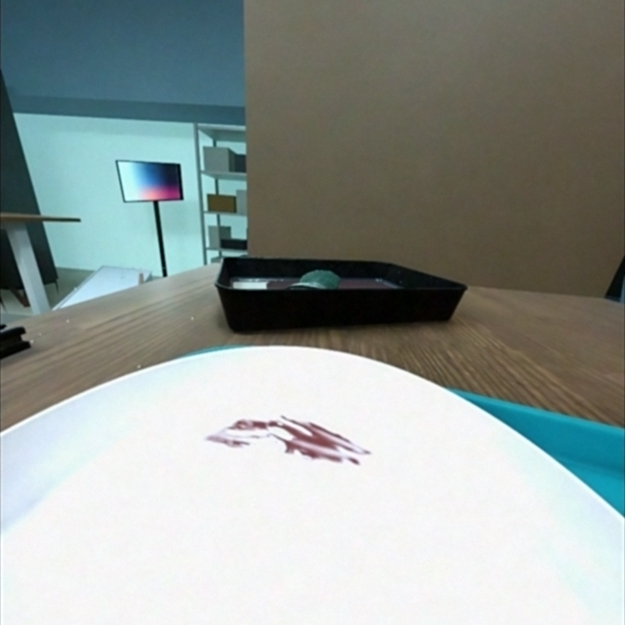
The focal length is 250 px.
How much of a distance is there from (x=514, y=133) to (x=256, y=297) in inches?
20.59

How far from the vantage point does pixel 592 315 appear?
0.362 m

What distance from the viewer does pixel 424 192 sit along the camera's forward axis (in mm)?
456

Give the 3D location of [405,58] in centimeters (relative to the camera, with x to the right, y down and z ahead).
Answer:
(14.9, -40.6, 39.7)

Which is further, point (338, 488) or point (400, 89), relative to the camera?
point (400, 89)

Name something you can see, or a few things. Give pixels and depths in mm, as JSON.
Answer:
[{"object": "black tray", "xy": [420, 296], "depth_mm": 252}]

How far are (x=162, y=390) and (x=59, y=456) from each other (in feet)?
0.122

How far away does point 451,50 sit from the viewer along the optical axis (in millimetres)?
389

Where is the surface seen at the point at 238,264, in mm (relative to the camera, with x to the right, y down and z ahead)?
(-107, -69, 359)

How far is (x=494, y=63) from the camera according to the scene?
38.9 centimetres

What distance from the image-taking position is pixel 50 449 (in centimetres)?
8.5

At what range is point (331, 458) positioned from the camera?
9.8cm

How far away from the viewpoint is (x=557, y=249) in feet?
1.526

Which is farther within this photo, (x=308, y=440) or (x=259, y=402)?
(x=259, y=402)

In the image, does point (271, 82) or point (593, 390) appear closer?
point (593, 390)

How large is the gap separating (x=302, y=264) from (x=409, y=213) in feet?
0.800

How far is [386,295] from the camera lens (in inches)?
9.40

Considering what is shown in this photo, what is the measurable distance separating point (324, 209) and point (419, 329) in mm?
325
